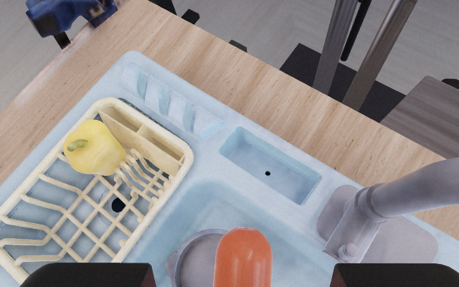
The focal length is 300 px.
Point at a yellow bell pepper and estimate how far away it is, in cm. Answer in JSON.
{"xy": [86, 156], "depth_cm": 27.9}
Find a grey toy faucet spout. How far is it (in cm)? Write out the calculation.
Position in the image: (396, 202)
Opposite edges: (406, 174), (415, 212)
Apparent span = sqrt((415 - 406)^2 + (212 - 174)^2) = 39 px
Real span ≈ 2.1 cm
Depth = focal length * real span / apparent span = 300 * 2.1 / 39 = 16.2 cm
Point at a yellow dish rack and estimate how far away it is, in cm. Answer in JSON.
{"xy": [135, 144], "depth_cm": 32.6}
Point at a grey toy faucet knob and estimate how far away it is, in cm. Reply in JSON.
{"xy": [353, 248], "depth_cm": 17.6}
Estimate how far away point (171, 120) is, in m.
0.30
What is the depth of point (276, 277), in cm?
30.3
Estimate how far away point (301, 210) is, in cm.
26.9
